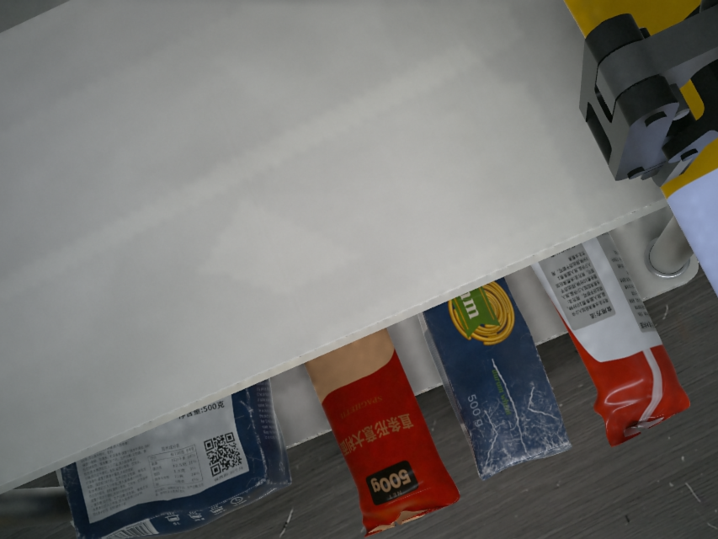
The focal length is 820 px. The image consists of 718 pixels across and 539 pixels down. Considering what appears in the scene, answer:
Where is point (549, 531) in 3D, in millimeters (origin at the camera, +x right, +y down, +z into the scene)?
(144, 198, 620)

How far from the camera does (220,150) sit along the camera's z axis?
35.0cm

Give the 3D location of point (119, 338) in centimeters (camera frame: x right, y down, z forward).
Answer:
(-9.8, 2.8, 33.9)

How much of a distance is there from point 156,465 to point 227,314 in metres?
0.257

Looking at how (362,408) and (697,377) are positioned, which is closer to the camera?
(362,408)

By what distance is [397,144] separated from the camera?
33.7cm

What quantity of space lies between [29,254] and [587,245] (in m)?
0.360

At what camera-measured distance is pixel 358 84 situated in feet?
1.134

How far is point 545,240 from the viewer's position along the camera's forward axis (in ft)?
1.043

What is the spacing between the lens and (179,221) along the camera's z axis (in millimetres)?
346

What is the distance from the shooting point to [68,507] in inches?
22.14

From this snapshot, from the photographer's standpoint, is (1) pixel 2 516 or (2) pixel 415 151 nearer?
(2) pixel 415 151

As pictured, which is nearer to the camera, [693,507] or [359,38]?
[359,38]

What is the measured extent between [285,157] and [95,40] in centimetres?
10.8

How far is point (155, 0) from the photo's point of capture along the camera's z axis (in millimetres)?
372

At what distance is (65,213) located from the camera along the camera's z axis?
0.356 m
